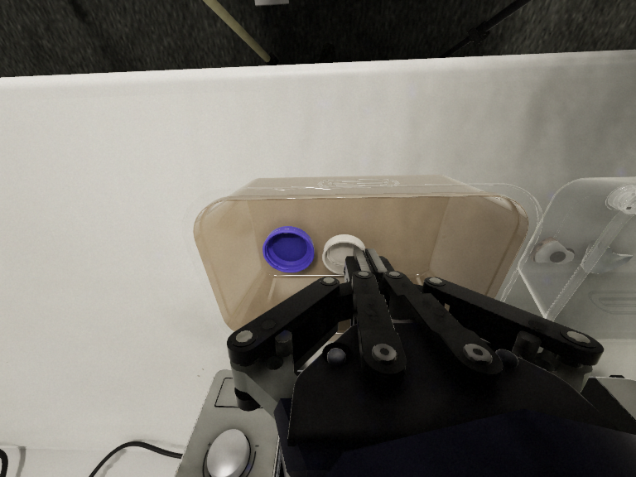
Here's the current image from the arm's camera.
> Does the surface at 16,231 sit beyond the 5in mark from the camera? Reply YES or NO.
YES
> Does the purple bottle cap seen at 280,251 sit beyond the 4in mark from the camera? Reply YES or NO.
YES
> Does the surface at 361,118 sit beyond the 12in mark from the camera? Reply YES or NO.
NO
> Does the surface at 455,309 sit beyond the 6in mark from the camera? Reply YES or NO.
NO
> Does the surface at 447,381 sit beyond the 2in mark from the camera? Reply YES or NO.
YES
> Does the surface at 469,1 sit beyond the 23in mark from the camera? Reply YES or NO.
YES
